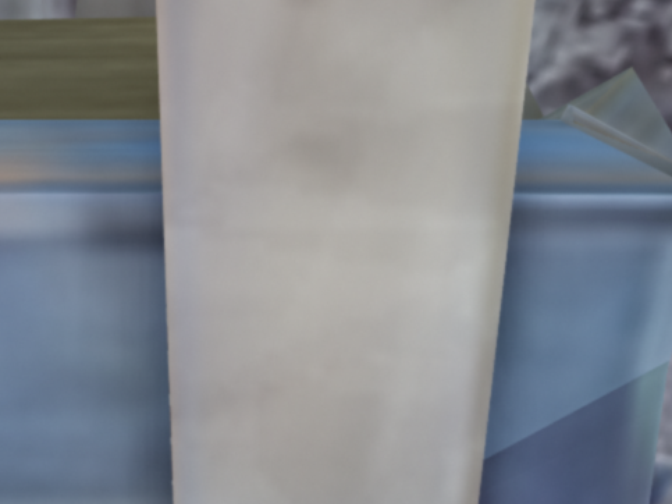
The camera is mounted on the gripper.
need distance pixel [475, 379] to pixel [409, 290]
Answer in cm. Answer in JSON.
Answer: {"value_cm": 1.1}
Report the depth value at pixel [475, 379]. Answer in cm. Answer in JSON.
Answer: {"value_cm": 13.3}
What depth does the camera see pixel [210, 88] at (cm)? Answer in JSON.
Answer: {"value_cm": 11.8}
